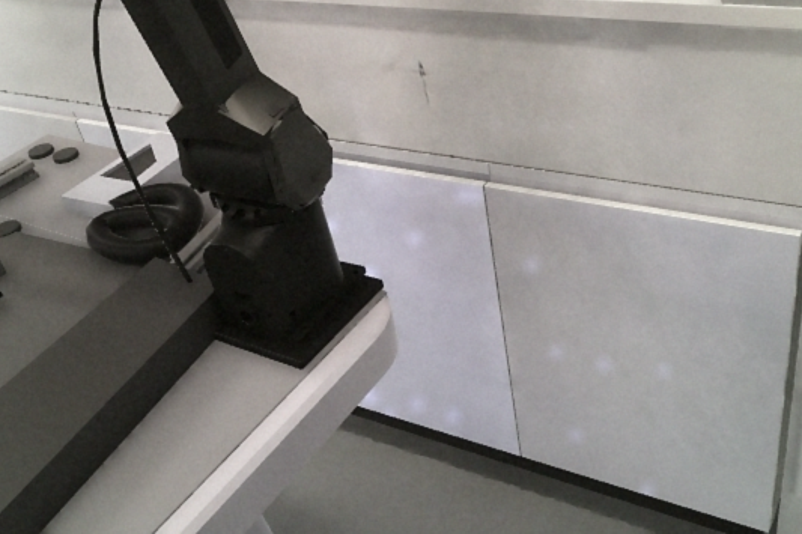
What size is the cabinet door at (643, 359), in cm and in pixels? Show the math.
Actual size ≈ 37.1 cm
Edge pixels: (505, 338), (785, 381)
Size in the image = √((785 − 505)² + (381 − 338)²) = 283 px
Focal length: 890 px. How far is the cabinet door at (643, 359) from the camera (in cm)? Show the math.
Depth = focal length × actual size / size in the image = 890 × 37.1 / 283 = 116.7 cm
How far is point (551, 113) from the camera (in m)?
1.01
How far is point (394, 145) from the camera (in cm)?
115.6
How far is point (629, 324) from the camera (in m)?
1.12
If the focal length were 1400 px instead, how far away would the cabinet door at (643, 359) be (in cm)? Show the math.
Depth = focal length × actual size / size in the image = 1400 × 37.1 / 283 = 183.5 cm
